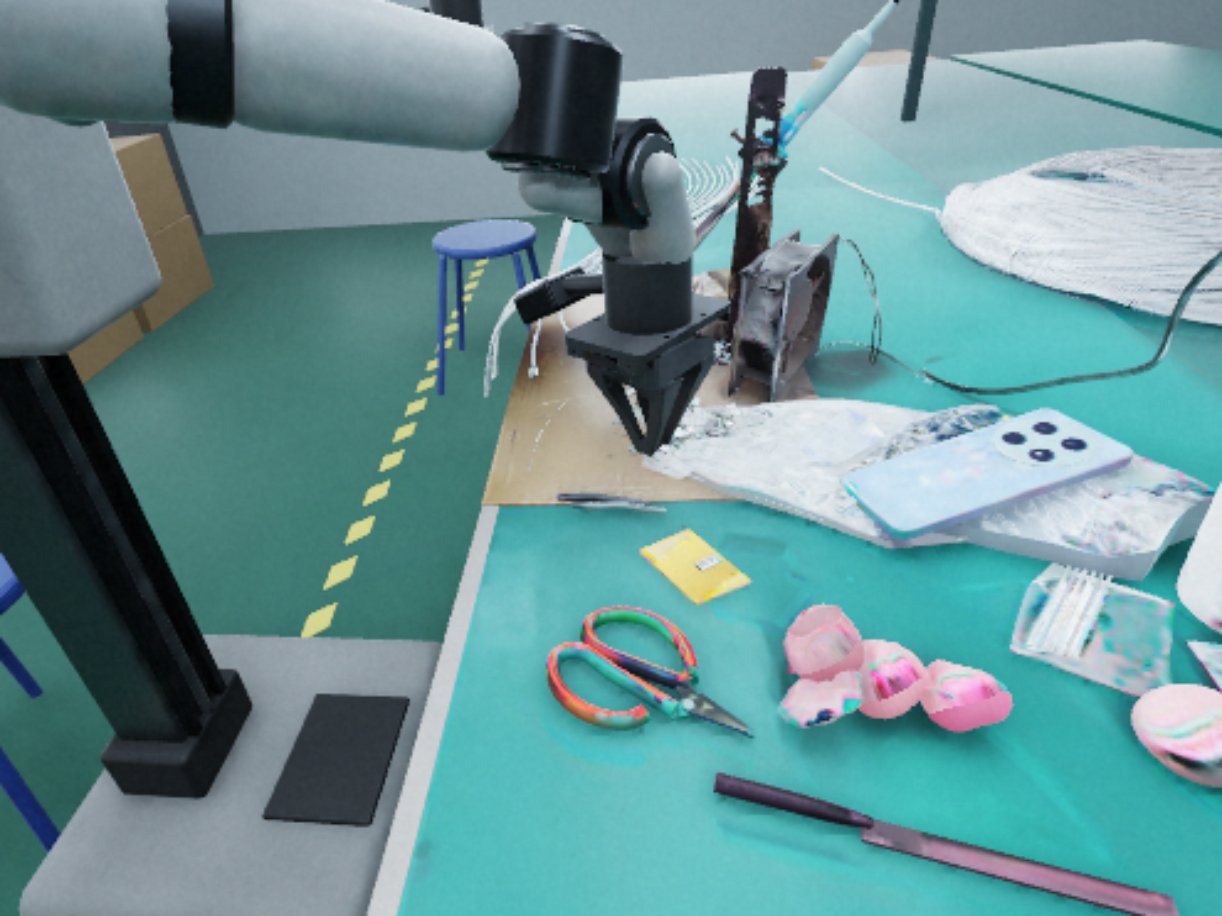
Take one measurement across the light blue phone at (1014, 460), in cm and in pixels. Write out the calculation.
True span ≈ 16.8 cm
Opposite edges: (864, 510), (1100, 432)
Apparent span = √((1100 − 864)² + (510 − 432)²) = 249 px
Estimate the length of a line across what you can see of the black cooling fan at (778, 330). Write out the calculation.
True span ≈ 15.3 cm
Opposite edges: (770, 402), (791, 232)
Apparent span = √((791 − 770)² + (402 − 232)²) = 171 px
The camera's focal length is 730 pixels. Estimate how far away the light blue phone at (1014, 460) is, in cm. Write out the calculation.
Depth = focal length × true span / apparent span = 730 × 16.8 / 249 = 49.3 cm
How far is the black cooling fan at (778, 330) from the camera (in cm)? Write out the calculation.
Depth = focal length × true span / apparent span = 730 × 15.3 / 171 = 65.3 cm
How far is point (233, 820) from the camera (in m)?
0.957
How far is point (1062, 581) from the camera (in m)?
0.429
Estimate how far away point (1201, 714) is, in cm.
33.2
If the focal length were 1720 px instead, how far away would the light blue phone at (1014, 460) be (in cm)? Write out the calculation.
Depth = focal length × true span / apparent span = 1720 × 16.8 / 249 = 116.0 cm
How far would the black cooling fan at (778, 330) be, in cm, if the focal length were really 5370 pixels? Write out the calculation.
Depth = focal length × true span / apparent span = 5370 × 15.3 / 171 = 480.5 cm
